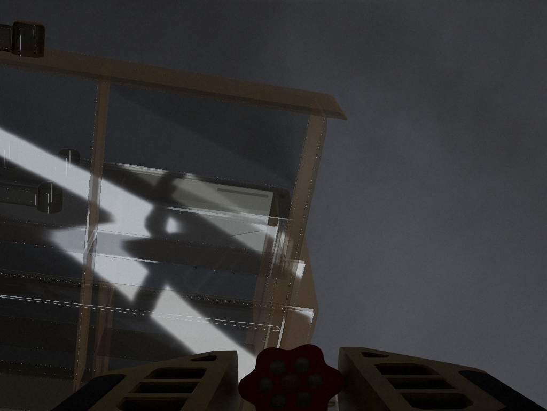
What's farther from the viewpoint: the spot at <396, 174> or the spot at <70, 400>? -> spot at <396, 174>
Depth of the spot at <352, 16> from the viewer (inches)? Just the number. -> 11.1
distance from the spot at <226, 47> to the spot at <396, 174> (inches)? Just the number. -> 4.0
depth of the spot at <509, 207>
Measure in inches. Just the number. -> 12.8
What's the depth of the spot at <362, 122> in this frame (inches)? Just the number. -> 11.9
camera to the spot at <208, 16> distance pls
Measure in inches. Just the number. -> 11.0
Estimate the camera's range to the spot at <226, 47>. Measure in inches. Just the number. -> 11.2
How distant is the spot at <208, 16> from the spot at <352, 16> (inches)? Just the number. -> 2.4
